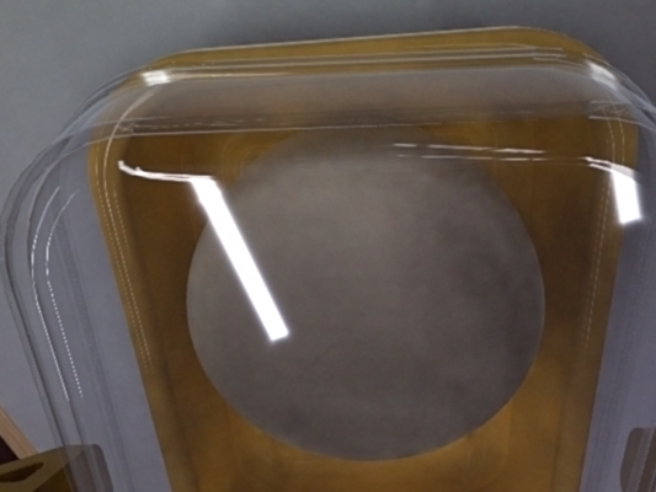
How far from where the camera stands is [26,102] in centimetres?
11.8

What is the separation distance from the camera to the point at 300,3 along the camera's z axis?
0.356 feet

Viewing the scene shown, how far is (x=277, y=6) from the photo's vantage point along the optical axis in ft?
0.357

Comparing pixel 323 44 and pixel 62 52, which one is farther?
pixel 62 52

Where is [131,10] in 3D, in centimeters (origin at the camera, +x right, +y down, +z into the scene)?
(-4.1, -4.9, 11.0)

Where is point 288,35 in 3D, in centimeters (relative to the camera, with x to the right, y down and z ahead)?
(-0.8, -4.4, 11.1)

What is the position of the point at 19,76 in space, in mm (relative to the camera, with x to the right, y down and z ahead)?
(-68, -37, 116)

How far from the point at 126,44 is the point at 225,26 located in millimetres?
22

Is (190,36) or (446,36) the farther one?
(190,36)

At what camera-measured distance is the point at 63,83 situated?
116 millimetres

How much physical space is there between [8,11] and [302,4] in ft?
0.202

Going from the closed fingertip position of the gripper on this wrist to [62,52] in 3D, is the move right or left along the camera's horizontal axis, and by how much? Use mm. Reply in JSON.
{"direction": "left", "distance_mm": 63}

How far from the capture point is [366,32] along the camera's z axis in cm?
11.0

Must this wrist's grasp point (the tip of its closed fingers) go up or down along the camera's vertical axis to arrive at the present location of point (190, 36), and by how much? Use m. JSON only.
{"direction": "up", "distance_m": 0.082}

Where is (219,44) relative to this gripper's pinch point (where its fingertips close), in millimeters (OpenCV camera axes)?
(-29, -80, 20)

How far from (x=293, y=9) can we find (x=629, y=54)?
0.071 m

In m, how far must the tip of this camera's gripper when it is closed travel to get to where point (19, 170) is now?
0.102

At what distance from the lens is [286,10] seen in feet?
0.358

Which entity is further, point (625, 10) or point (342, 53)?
point (625, 10)

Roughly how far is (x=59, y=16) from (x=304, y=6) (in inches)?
2.02

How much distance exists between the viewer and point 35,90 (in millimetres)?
117

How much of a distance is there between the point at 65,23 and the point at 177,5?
0.024 metres

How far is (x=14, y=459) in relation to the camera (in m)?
0.337

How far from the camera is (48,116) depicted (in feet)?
0.392
